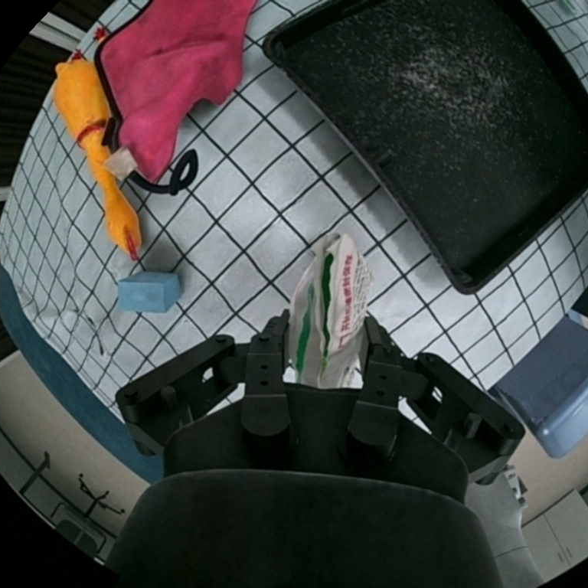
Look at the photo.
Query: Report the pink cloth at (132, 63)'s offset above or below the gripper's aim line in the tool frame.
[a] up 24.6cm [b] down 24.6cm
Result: a
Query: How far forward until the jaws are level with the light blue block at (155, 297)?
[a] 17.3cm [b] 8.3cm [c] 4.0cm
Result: c
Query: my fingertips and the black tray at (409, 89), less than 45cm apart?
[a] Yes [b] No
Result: a
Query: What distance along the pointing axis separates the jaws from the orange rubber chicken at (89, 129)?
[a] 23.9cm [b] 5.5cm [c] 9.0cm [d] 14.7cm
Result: b
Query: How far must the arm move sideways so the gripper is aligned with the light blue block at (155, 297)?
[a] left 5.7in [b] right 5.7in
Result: a
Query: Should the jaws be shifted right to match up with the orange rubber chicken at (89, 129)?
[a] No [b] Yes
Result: a
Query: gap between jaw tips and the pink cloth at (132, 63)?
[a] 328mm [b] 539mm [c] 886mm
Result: a
